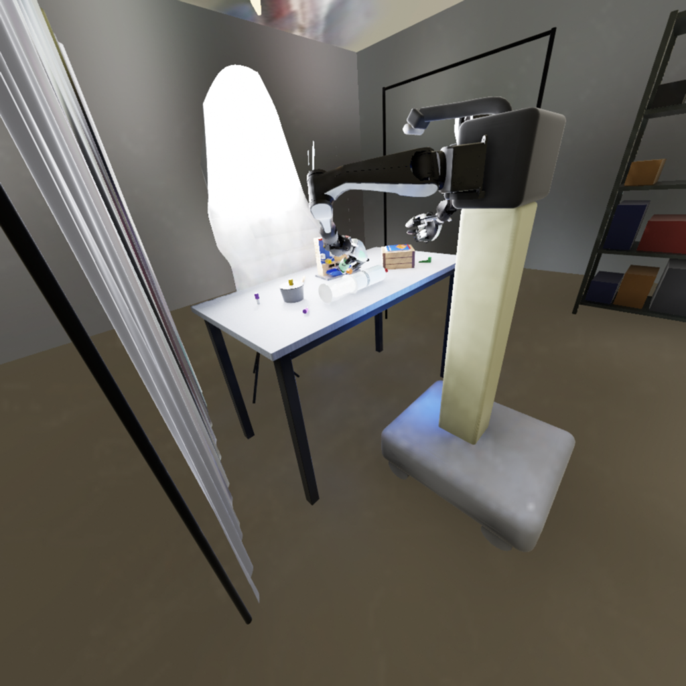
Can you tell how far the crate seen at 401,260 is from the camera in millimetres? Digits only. 1369
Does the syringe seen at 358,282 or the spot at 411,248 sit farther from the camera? spot at 411,248
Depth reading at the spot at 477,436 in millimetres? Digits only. 1090
